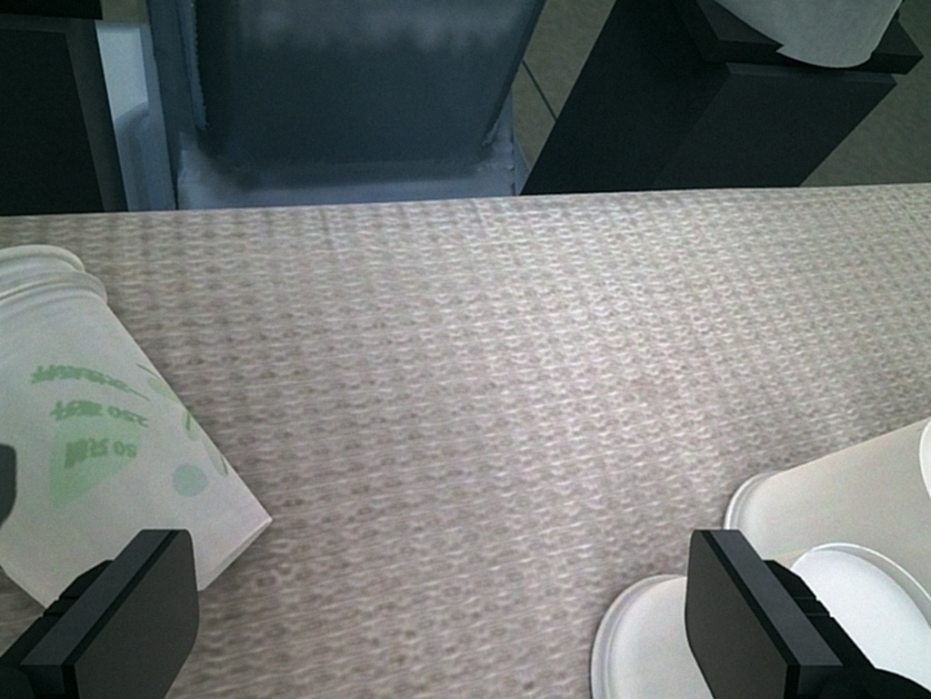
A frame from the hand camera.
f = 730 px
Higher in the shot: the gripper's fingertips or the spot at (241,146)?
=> the spot at (241,146)
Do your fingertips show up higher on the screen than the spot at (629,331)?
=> no
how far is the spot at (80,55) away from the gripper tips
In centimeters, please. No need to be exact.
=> 35
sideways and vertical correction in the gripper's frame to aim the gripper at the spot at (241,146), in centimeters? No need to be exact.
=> left: 14; up: 8
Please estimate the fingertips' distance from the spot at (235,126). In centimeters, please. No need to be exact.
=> 38
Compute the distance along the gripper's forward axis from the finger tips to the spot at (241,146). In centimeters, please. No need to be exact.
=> 36
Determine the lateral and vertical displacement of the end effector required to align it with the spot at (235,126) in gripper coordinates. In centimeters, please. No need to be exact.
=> left: 14; up: 9
